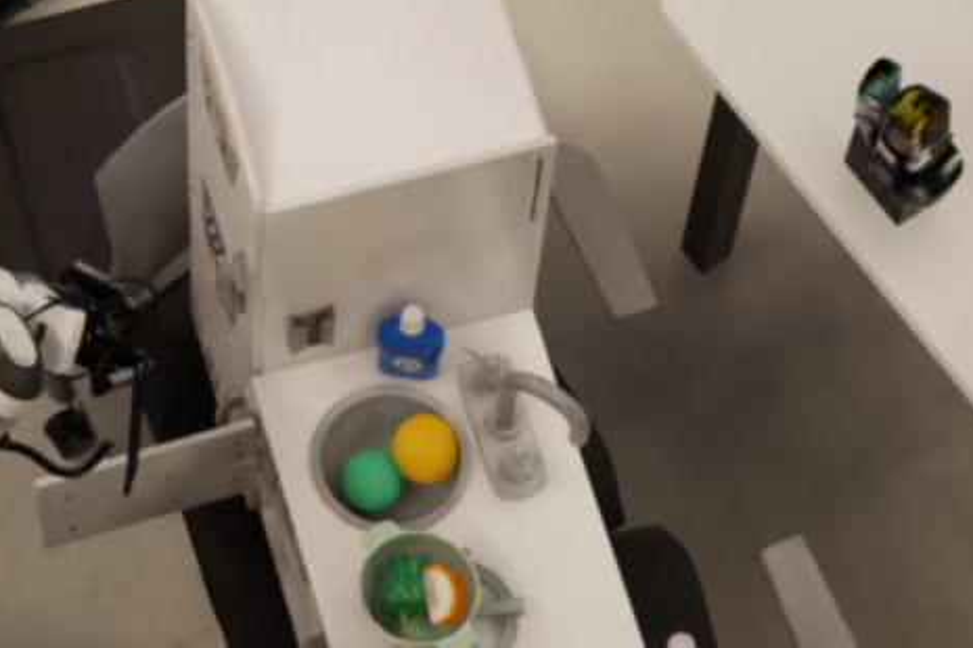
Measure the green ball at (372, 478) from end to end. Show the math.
True size: about 6.3 cm
Opposite edges: (372, 449), (372, 512)
Size in pixels = 512 - 449 = 63 px
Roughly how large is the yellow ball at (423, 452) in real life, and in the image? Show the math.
True size: about 7.0 cm
Opposite edges: (423, 413), (423, 482)
Size in pixels = 482 - 413 = 69 px
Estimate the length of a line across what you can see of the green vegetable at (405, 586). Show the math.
True size: about 6.5 cm
Opposite edges: (396, 618), (414, 555)
Size in pixels = sqrt((414 - 396)^2 + (618 - 555)^2) = 66 px
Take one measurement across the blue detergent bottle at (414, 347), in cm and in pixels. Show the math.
True size: about 7.0 cm
Opposite edges: (374, 342), (443, 352)
Size in pixels = sqrt((443 - 374)^2 + (352 - 342)^2) = 70 px
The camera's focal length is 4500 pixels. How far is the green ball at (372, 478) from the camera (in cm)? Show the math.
Depth = focal length * true size / size in pixels = 4500 * 6.3 / 63 = 450.0 cm
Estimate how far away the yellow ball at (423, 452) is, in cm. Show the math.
Depth = focal length * true size / size in pixels = 4500 * 7.0 / 69 = 456.5 cm
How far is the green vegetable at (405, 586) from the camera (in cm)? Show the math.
Depth = focal length * true size / size in pixels = 4500 * 6.5 / 66 = 443.2 cm
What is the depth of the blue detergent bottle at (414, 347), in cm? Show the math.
Depth = focal length * true size / size in pixels = 4500 * 7.0 / 70 = 450.0 cm
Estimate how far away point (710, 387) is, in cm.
555.2
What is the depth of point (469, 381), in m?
4.574
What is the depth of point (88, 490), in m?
4.682
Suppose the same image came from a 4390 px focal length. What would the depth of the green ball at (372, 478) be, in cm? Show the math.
Depth = focal length * true size / size in pixels = 4390 * 6.3 / 63 = 439.0 cm
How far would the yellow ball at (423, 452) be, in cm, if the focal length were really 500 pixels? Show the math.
Depth = focal length * true size / size in pixels = 500 * 7.0 / 69 = 50.7 cm
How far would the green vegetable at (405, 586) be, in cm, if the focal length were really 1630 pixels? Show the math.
Depth = focal length * true size / size in pixels = 1630 * 6.5 / 66 = 160.5 cm
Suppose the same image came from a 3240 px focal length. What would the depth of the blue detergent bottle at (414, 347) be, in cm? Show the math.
Depth = focal length * true size / size in pixels = 3240 * 7.0 / 70 = 324.0 cm
